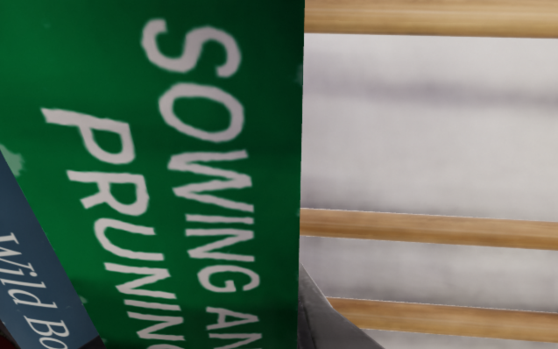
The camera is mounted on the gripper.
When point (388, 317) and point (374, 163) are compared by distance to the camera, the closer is point (388, 317).
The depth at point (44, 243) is 3.4 inches.
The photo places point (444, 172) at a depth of 12.3 inches.
